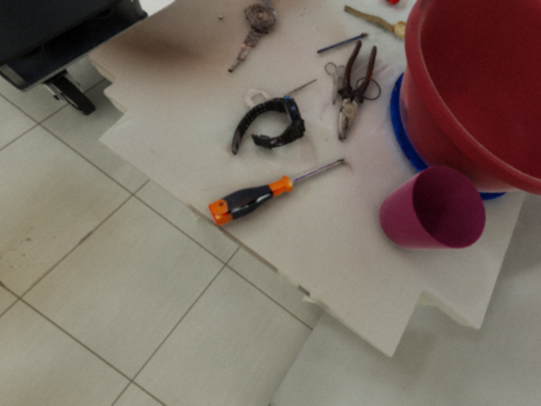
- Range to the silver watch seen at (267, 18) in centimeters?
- 42.7 centimeters
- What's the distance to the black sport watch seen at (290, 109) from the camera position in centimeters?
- 33.0 centimeters
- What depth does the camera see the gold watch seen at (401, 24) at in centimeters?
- 46.1 centimeters
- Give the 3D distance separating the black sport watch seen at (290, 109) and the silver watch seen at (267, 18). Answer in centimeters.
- 21.5 centimeters
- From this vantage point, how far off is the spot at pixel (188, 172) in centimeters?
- 34.5 centimeters
